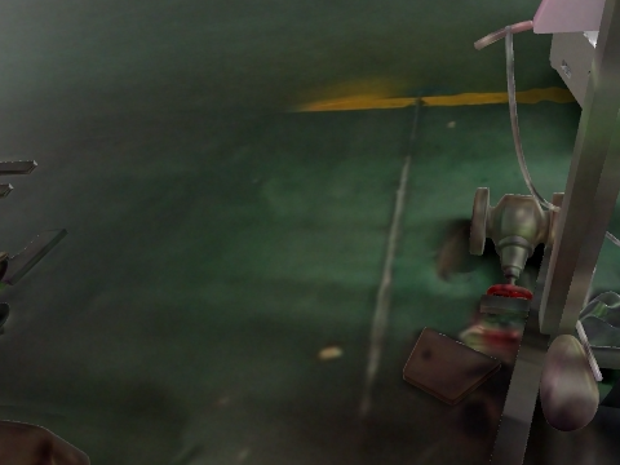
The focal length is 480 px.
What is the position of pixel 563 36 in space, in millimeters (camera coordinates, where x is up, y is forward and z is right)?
(588, 1406, 762)

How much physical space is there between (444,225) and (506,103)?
57.0cm

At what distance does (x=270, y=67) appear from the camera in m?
2.042

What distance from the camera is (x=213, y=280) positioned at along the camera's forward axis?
50.33 inches

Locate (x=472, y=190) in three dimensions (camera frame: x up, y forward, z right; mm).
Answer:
(115, 1293, 443)

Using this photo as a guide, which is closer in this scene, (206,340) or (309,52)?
(206,340)

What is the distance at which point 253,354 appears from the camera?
1096 mm

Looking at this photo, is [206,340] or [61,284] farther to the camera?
[61,284]

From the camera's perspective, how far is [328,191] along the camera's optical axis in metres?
1.420

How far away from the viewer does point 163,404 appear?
1061 mm

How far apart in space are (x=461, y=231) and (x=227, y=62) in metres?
1.432

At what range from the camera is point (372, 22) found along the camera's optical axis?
2.136 meters

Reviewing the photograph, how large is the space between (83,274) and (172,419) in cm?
58.5

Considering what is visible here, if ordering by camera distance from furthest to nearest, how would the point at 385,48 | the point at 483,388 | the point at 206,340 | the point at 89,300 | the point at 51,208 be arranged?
the point at 385,48 > the point at 51,208 > the point at 89,300 > the point at 206,340 > the point at 483,388

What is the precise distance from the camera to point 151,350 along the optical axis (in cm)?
116.9

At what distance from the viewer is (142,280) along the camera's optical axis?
1.337 metres

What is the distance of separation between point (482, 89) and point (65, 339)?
1463 mm
